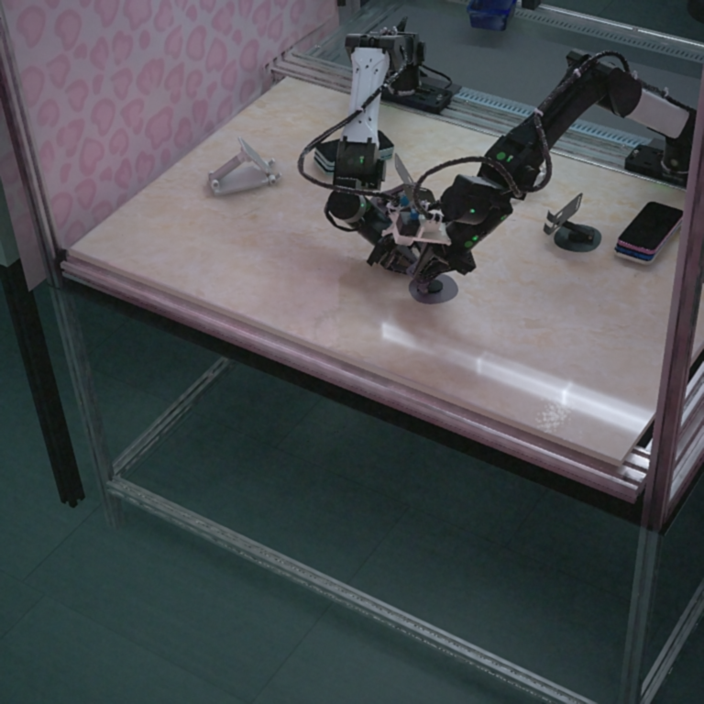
How far off is the white phone stand near (230, 178) from whoever took this picture, in meters? A rough figure will do. Return JSON. -> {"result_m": 2.7}
How far into the scene is the surface at (136, 8), counting from the camera, in meters? A rough figure will do. Return JSON. -> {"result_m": 2.6}
how far the white phone stand near (230, 178) from the surface at (668, 215)
(Unit: meters) A rough figure will do. Return JSON. -> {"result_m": 0.8}
depth of the surface at (696, 572)
(Unit: meters) A rough figure will do. Return JSON. -> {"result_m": 2.9}
Estimate the camera's range to the surface at (420, 454). (Unit: meters) A rough figure will do. Return JSON. -> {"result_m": 3.2}
Tell me how far into the scene the surface at (668, 215) sits, measured from the camera. (Unit: meters) A rough figure will do. Return JSON. -> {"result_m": 2.5}
Distance of the surface at (649, 524) from the lens, in meters? A rough figure will do. Return JSON. -> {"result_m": 2.1}
Can you tell how far the surface at (599, 656) is from the camera, in meters? A rough figure will do. Return JSON. -> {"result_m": 2.8}
